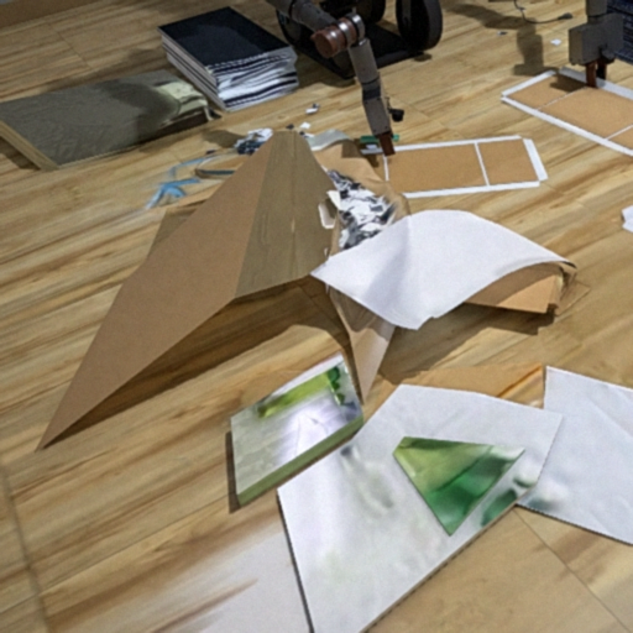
1. Is the green four-sided sheet at (456, 471) less than 2 m away from where the picture was taken? Yes or no?
Yes.
2. Is the white green rectangular block at (336, 409) less than 2 m away from where the picture was taken? Yes or no?
Yes.
3. Is the grey-brown rectangular slab at (157, 100) less than 1 m away from where the picture was taken? Yes or no?
No.
4. Is the brown cardboard panels at (582, 118) less than 0.79 m away from where the picture was taken? Yes or no?
No.
5. Is the surface at (92, 144) less than 0.98 m away from where the picture was taken? Yes or no?
No.
6. Is the surface at (345, 265) less than 0.7 m away from where the picture was taken? Yes or no?
No.
7. Need depth of the surface at (470, 218) from the camera. Use m. Round it. Number only.
1.4
